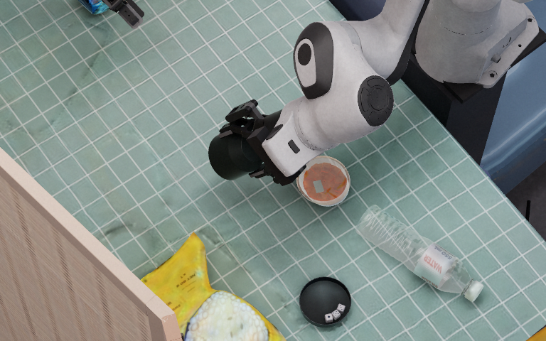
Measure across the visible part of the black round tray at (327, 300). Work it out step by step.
Actual size ≈ 8.3 cm
Endpoints: (299, 301), (351, 301)
Size in the image = 351 - 299 = 52 px
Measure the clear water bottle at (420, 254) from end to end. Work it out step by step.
Actual size ≈ 20.5 cm
Endpoints: (361, 216), (469, 287)
Size in the image = √((469 - 361)² + (287 - 216)²) = 129 px
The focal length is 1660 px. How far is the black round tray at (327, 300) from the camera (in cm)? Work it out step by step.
Depth = focal length × actual size / size in the image = 1660 × 8.3 / 52 = 265.0 cm
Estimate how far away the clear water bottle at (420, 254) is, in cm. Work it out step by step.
Depth = focal length × actual size / size in the image = 1660 × 20.5 / 129 = 263.8 cm
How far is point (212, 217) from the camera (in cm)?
272.4
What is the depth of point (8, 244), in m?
2.002
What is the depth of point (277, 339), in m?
2.597
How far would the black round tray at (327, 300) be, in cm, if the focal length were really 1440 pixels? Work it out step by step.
Depth = focal length × actual size / size in the image = 1440 × 8.3 / 52 = 229.8 cm
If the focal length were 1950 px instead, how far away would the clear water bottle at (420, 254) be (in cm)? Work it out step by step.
Depth = focal length × actual size / size in the image = 1950 × 20.5 / 129 = 309.9 cm
